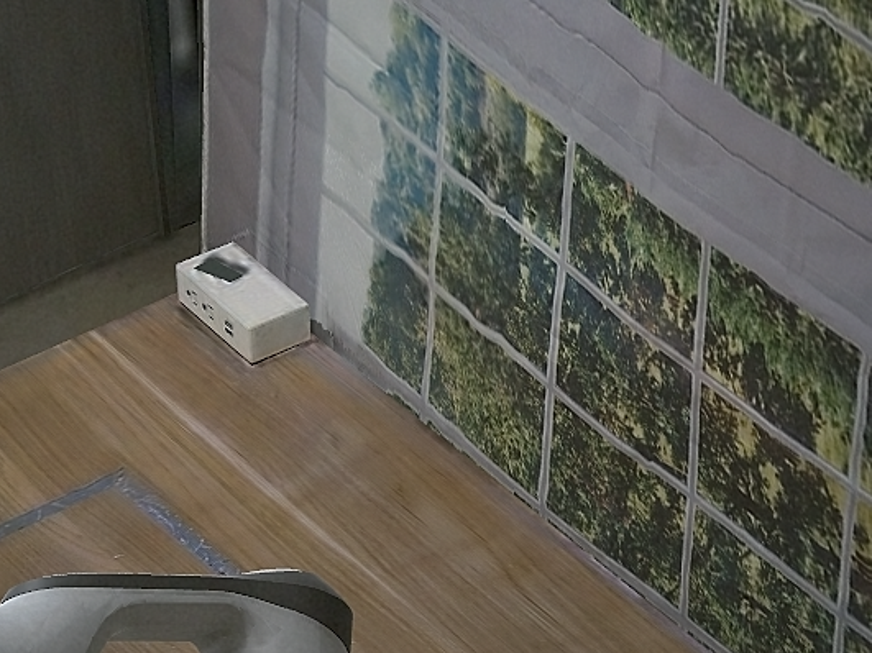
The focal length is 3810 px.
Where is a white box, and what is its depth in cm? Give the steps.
Pixel: (258, 335)
Endpoints: (215, 333), (269, 272)
Size in pixels = √((269 − 215)² + (333 − 272)²) = 81 px
True size ≈ 8.1 cm
Distance = focal length × true size / size in pixels = 3810 × 8.1 / 81 = 381.0 cm
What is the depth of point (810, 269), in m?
3.045
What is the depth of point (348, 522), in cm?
353.3
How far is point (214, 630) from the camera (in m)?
2.512
